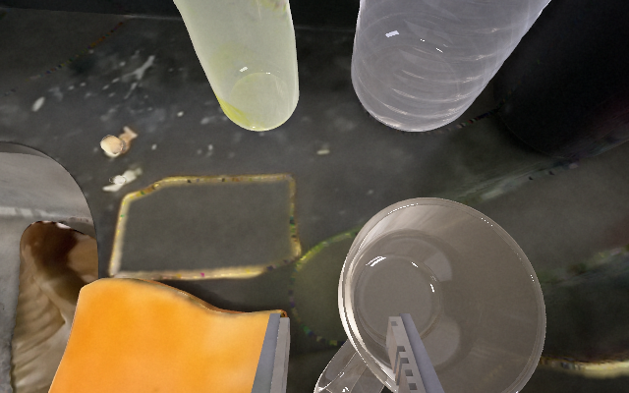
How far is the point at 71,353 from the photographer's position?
168mm

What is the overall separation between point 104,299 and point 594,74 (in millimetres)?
279

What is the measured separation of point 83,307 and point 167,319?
0.049m

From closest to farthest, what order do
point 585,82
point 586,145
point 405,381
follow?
point 405,381 → point 585,82 → point 586,145

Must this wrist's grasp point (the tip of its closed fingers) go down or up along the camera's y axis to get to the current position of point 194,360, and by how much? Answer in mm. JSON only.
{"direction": "down", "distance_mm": 36}

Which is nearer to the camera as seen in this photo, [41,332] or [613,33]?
[613,33]

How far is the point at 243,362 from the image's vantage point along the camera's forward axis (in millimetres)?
160

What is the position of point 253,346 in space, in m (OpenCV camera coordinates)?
(-0.031, 0.076, 0.163)

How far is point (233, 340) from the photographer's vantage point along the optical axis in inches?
6.39

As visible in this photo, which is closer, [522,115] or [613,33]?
[613,33]

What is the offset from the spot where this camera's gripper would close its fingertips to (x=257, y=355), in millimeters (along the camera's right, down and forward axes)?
(-38, 34, 51)

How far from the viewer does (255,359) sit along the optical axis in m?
0.162

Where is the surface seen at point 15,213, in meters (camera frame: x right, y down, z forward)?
(-0.328, 0.019, 0.353)

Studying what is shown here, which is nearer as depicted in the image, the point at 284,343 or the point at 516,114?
the point at 284,343

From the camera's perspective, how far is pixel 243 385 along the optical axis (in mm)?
157

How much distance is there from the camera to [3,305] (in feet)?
1.085

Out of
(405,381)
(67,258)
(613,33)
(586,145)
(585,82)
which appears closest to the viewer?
(405,381)

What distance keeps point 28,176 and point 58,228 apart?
0.060m

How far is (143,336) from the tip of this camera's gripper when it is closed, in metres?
0.113

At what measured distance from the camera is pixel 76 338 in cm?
17.0

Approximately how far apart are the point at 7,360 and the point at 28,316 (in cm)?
4.3

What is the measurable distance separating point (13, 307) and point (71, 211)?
4.27 inches

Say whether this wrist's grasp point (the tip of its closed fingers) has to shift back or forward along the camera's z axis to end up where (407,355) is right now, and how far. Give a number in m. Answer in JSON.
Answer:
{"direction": "back", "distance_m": 0.017}

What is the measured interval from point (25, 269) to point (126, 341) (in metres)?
0.251

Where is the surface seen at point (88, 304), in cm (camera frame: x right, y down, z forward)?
(-12.2, 5.8, 17.4)

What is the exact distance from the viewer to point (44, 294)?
31.4 centimetres

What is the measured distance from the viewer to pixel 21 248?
32.3 centimetres
